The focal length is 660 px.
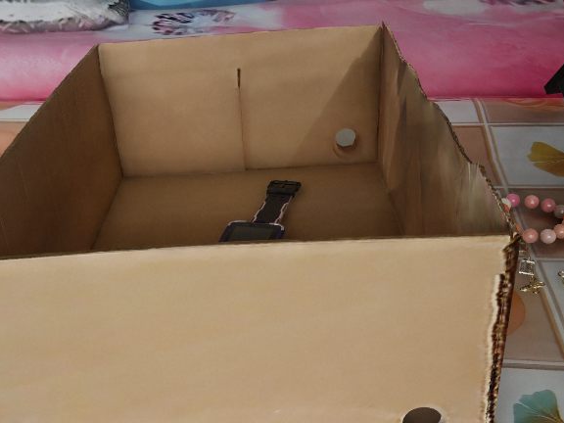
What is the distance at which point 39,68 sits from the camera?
2.419ft

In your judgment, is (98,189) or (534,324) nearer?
(534,324)

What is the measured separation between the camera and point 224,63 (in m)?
0.518

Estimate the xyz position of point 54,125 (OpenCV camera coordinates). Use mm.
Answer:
(-142, -53, 406)

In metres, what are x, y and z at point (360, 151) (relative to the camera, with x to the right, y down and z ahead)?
(0.066, -0.050, 0.557)

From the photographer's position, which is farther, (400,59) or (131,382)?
(400,59)

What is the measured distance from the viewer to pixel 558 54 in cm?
69.8

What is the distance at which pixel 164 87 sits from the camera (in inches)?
20.72

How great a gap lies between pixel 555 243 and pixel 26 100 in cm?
55.3

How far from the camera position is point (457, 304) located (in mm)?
257

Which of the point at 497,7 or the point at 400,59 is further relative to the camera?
the point at 497,7

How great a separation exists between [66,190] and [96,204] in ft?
0.212

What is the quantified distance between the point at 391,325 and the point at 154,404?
0.105m

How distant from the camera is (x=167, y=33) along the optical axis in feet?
2.803

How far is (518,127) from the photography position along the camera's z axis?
599 mm

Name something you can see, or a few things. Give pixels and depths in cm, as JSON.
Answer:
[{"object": "purple smartwatch", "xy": [278, 197], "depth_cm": 51.1}]

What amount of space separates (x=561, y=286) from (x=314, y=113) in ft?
0.753

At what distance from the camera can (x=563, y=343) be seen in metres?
0.368
